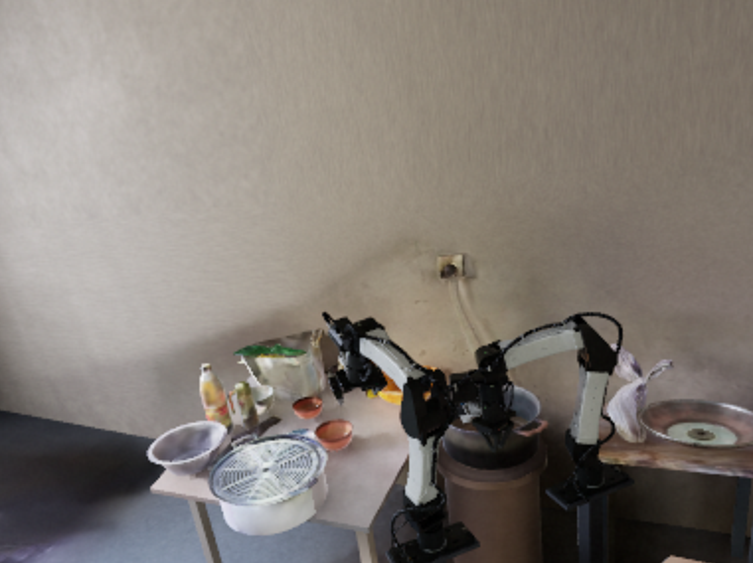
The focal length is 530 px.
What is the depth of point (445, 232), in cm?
184.4
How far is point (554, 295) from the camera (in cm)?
177.6
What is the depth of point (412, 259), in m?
1.93
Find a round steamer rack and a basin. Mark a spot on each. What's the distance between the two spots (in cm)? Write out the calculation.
Round steamer rack: at (273, 465), depth ~ 152.8 cm
Basin: at (200, 439), depth ~ 188.8 cm
Offset across the image ~ 30.5 cm
Depth offset = 188.8 - 152.8 = 36.0 cm
Straight-line distance = sqrt(offset across the image**2 + depth offset**2) = sqrt(30.5**2 + 36.0**2) = 47.2 cm
